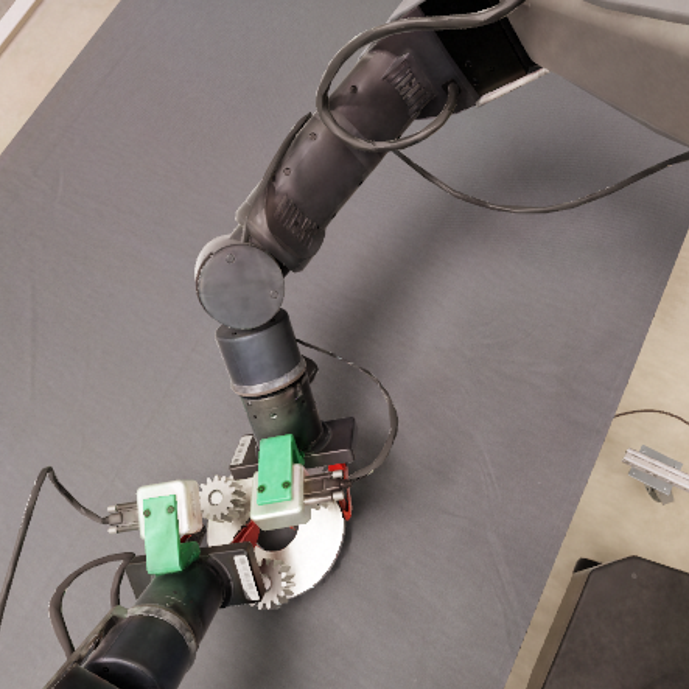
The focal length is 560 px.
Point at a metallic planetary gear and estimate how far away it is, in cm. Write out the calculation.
Pixel: (271, 570)
Edge pixels: (271, 609), (280, 560)
Size in the image = sqrt((280 - 271)^2 + (609 - 560)^2) = 50 px
True size: about 4.2 cm
Depth = focal length * true size / size in the image = 560 * 4.2 / 50 = 47.0 cm
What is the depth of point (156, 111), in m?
0.788
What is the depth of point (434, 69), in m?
0.394
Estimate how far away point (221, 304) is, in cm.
39.8
